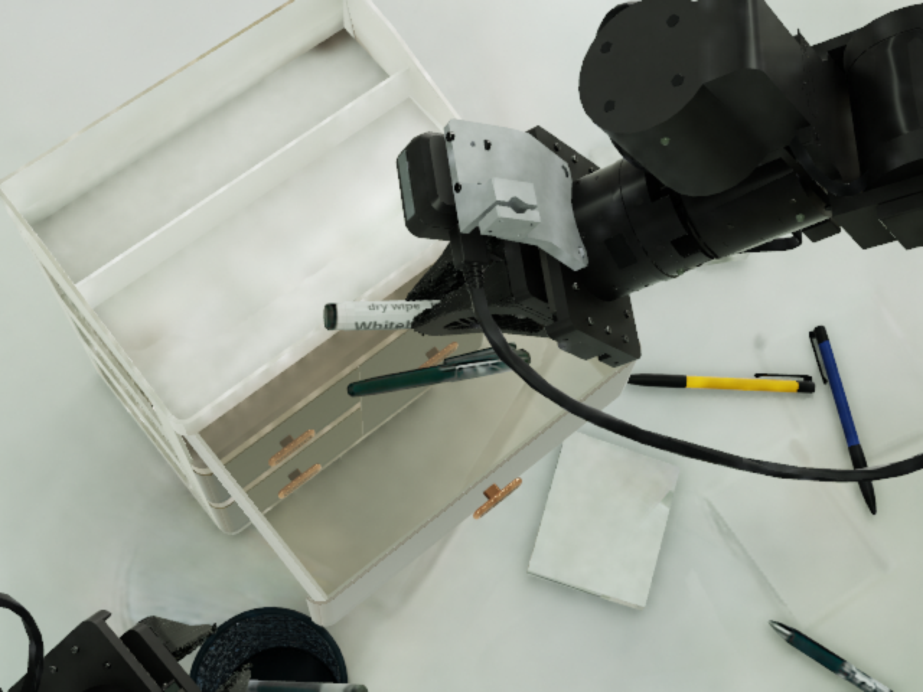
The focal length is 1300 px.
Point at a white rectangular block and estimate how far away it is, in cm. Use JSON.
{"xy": [612, 485], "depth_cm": 86.0}
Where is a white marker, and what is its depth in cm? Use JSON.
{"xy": [367, 317], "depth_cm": 62.9}
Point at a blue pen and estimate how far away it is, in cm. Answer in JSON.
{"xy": [840, 402], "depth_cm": 89.4}
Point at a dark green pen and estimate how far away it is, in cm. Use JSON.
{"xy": [466, 362], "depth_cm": 73.2}
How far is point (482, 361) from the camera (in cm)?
73.2
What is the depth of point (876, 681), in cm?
82.2
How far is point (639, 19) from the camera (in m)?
0.489
